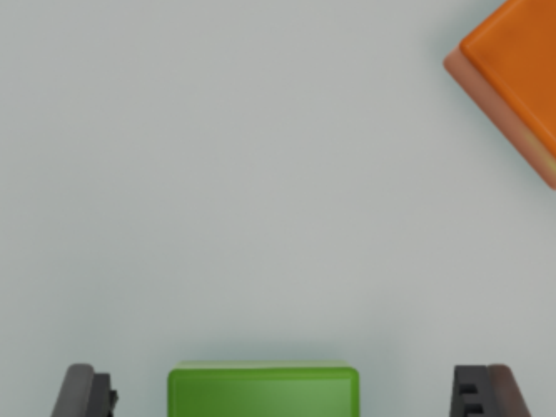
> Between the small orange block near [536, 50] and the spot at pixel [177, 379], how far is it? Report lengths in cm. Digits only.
7
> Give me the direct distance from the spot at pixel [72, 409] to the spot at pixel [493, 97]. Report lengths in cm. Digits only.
8
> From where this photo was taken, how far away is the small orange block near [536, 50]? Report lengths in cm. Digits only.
17
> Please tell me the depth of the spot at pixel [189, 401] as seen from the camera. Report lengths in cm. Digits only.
16
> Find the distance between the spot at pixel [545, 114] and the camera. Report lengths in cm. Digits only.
17
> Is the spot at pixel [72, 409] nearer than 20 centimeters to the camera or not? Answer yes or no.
Yes
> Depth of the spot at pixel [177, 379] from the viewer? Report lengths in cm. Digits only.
16
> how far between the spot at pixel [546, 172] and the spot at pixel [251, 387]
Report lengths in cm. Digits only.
6
